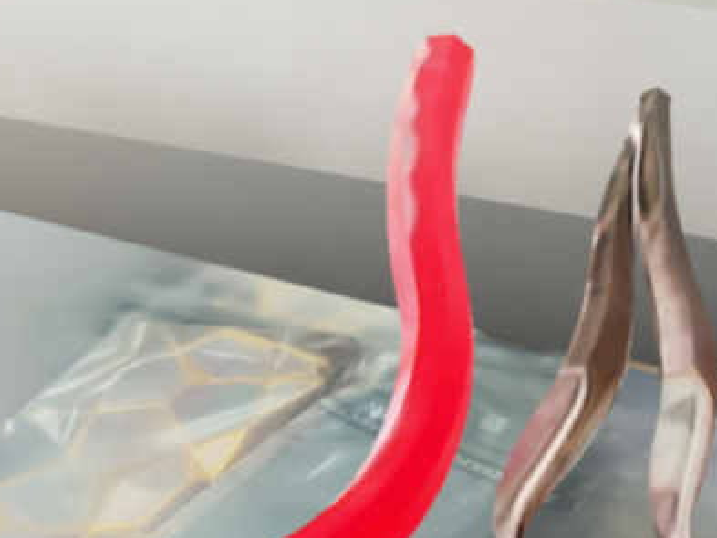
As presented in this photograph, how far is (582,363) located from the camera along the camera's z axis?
12.0cm

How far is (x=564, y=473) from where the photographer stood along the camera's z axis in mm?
112

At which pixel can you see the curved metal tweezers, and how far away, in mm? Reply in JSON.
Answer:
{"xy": [644, 205], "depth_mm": 154}

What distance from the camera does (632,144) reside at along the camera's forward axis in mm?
171

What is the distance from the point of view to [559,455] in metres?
0.11

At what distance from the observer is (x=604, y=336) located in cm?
12.5

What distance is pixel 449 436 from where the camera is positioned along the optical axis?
11.0 centimetres

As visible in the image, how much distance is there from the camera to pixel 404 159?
160mm

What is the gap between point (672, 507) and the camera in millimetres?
102
